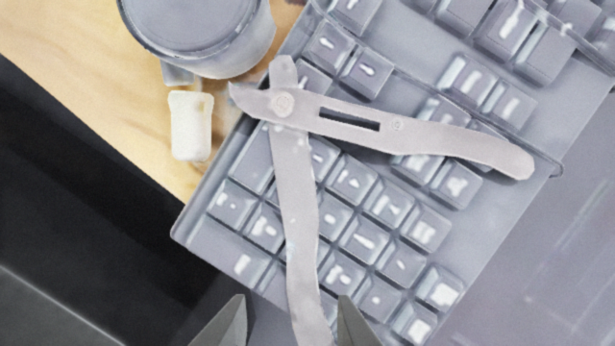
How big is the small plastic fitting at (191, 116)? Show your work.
Physical size ≈ 3.1 cm
Edge pixels: (191, 91), (191, 161)
Size in pixels = 161 − 91 = 70 px
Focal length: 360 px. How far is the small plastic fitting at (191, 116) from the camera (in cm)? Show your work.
Distance from the camera = focal length × physical size ÷ size in pixels = 360 × 3.1 ÷ 70 = 15.9 cm
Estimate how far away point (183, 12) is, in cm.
12.7
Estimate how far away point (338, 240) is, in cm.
16.0
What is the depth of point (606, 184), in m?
0.41
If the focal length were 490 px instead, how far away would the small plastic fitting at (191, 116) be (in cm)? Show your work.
Distance from the camera = focal length × physical size ÷ size in pixels = 490 × 3.1 ÷ 70 = 21.7 cm
